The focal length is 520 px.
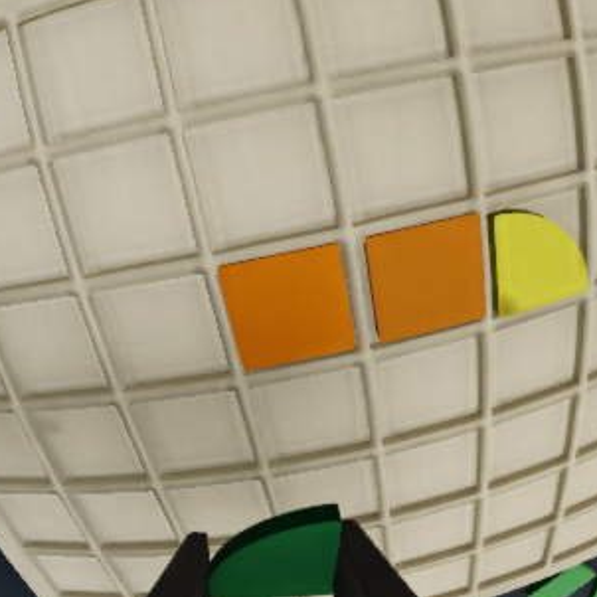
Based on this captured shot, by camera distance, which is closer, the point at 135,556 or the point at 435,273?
the point at 435,273

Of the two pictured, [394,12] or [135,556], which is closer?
[394,12]

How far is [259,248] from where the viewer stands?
0.333 ft

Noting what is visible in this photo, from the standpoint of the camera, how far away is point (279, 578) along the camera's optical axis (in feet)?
0.289

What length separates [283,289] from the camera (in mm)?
105

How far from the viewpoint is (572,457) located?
137 mm

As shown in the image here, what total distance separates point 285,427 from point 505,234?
0.222 ft

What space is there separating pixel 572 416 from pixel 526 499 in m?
0.034

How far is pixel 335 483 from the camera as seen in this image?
13.5 centimetres

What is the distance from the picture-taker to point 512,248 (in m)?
0.105

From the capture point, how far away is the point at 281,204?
102mm

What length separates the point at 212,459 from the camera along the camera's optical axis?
0.128 meters

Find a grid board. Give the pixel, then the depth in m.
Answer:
[127,153], 0.095 m

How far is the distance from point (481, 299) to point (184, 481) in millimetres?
84

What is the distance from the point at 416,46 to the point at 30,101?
7.7 centimetres

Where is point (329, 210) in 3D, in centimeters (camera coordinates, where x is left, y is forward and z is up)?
(-0.6, 10.3, 1.8)

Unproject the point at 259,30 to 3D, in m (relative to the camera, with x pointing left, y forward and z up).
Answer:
(0.007, 0.087, 0.050)

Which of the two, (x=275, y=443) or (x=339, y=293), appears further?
(x=275, y=443)
